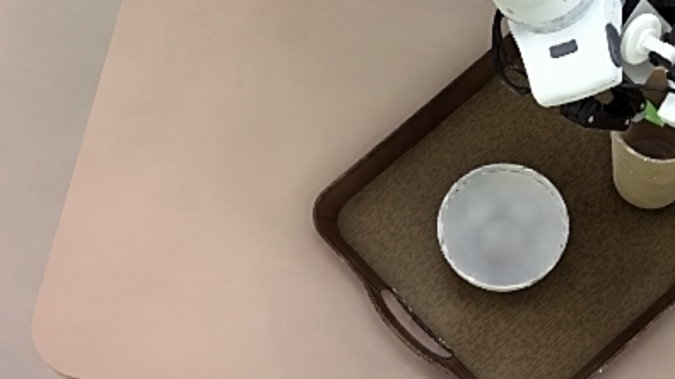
**i need the depth for the bowl at (516,229)
(A) 388 cm
(B) 217 cm**
B

**6 cm wide hole, the bowl at (516,229) pass or not
(A) No
(B) Yes**
A

